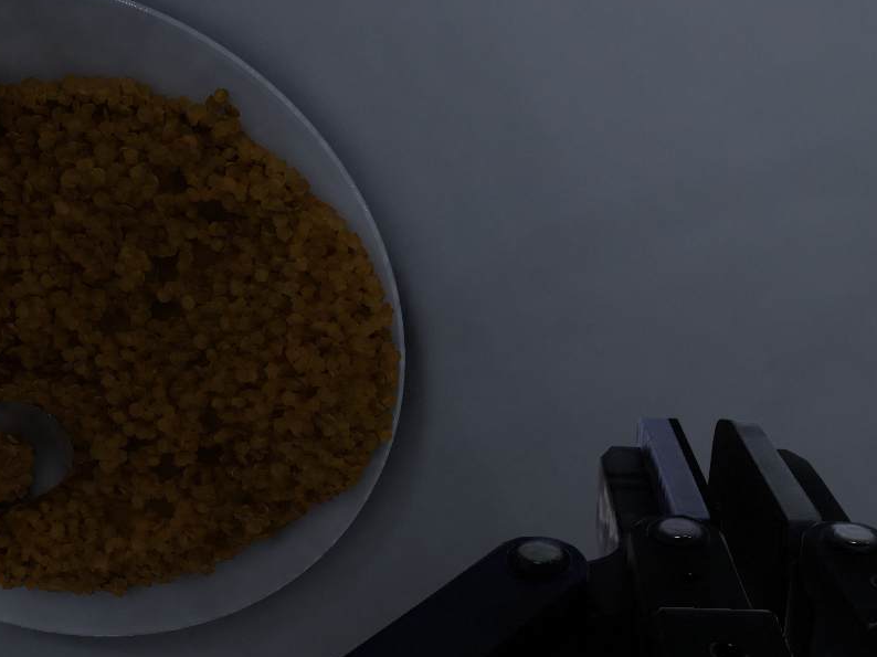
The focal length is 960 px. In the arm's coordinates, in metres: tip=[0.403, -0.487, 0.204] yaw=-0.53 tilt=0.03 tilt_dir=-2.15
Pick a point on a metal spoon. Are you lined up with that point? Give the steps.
Metal spoon: at (25, 426)
Spot straight below the gripper: (616, 282)
Gap right in the picture ≈ -0.169 m
Gap up in the picture ≈ -0.044 m
Picture right, in the arm's axes = (cos(yaw), sin(yaw)) = (cos(-0.53), sin(-0.53)) = (0.863, -0.506)
Picture up, in the arm's axes = (-sin(yaw), cos(yaw)) = (0.506, 0.863)
Move = gap right · picture right + gap up · picture up = -0.169 · (0.863, -0.506) + (-0.044) · (0.506, 0.863) = (-0.168, 0.048) m
Goal = tip + move = (0.403, -0.487) + (-0.168, 0.048) = (0.235, -0.439) m
Length of the move = √((-0.168)² + 0.048²) = 0.175 m
Lined up (within 0.02 m)? 0.175 ≥ 0.02, so no
